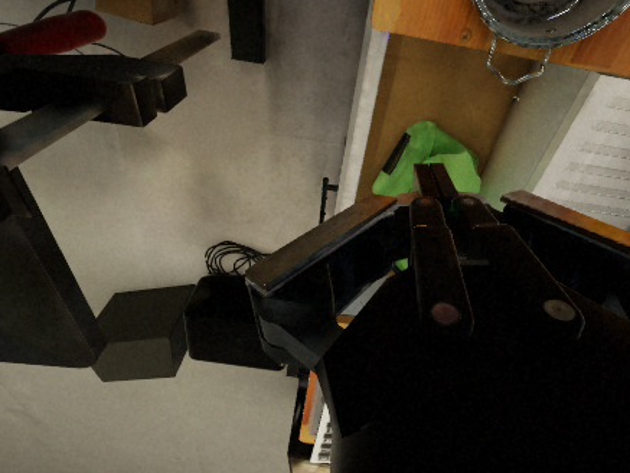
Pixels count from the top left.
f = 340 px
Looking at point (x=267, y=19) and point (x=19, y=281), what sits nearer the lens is point (x=19, y=281).
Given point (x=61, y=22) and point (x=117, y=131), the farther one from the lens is point (x=117, y=131).
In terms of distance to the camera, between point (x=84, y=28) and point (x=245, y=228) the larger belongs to point (x=245, y=228).
